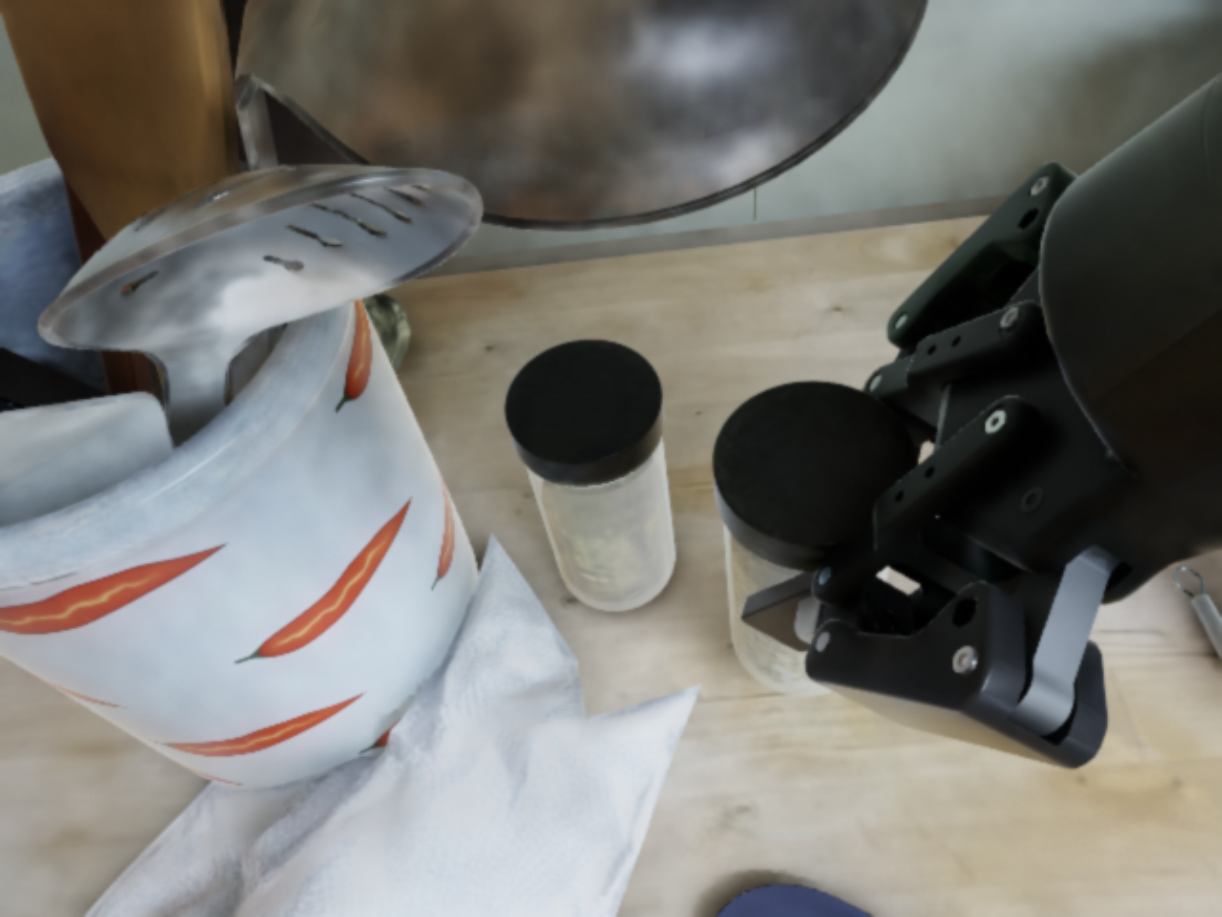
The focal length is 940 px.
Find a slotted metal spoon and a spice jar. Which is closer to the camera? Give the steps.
Slotted metal spoon: at (224, 304), depth ≈ 17.3 cm
Spice jar: at (608, 551), depth ≈ 32.2 cm
Depths: 17.3 < 32.2
Closer to the camera: slotted metal spoon
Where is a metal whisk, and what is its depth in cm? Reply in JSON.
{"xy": [1201, 602], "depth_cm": 33.4}
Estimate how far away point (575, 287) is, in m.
0.47
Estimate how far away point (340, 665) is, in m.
0.28
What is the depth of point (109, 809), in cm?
34.0
